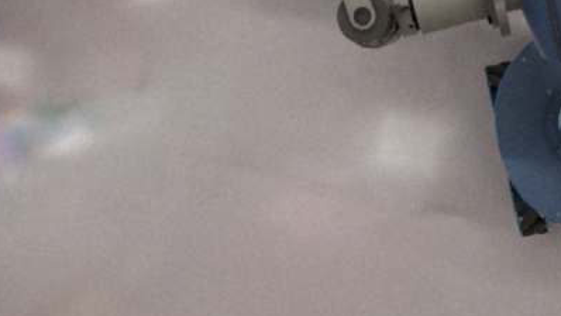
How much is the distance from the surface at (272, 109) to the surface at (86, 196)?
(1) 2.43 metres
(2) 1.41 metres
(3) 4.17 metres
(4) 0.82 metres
4
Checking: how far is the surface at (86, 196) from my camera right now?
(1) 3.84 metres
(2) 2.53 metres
2
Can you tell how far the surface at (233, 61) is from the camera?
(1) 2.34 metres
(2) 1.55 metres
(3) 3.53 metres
1
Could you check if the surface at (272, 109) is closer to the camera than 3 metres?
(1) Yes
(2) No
1
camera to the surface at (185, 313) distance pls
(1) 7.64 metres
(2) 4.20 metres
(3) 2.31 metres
3
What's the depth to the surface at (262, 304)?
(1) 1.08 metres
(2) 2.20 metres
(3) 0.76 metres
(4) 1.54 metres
2
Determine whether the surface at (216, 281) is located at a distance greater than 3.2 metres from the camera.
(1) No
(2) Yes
1
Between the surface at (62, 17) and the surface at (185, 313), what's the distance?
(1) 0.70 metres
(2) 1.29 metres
2
